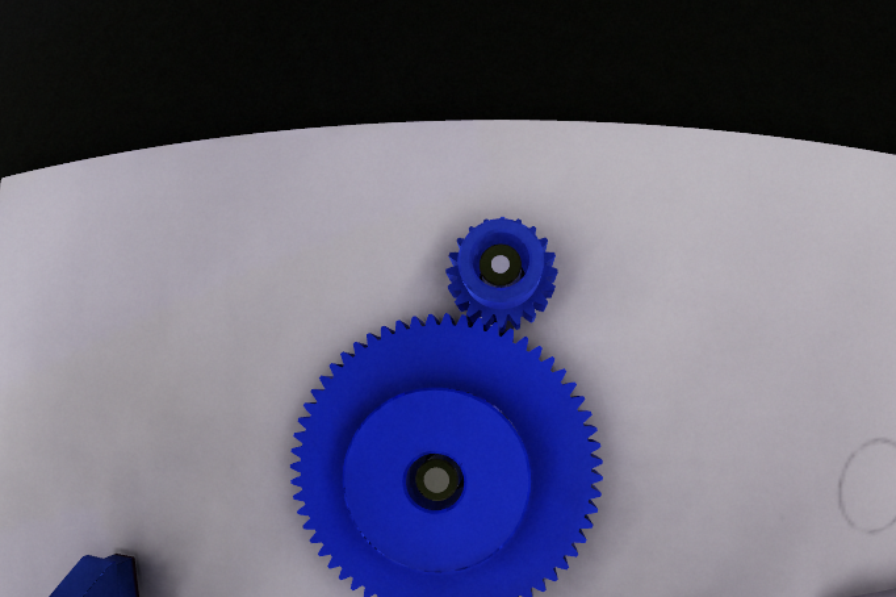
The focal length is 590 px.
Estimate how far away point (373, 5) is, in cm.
13.6
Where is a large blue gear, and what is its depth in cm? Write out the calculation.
Location: (465, 374)
Opposite edges: (329, 364), (558, 568)
Apparent size = √((558 - 329)² + (568 - 364)²) = 307 px
Actual size ≈ 6.0 cm
Distance from the camera = focal length × actual size / apparent size = 590 × 6.0 / 307 = 11.5 cm
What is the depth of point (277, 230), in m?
0.124
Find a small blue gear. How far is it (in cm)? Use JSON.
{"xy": [516, 234], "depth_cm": 10.4}
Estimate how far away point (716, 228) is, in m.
0.125
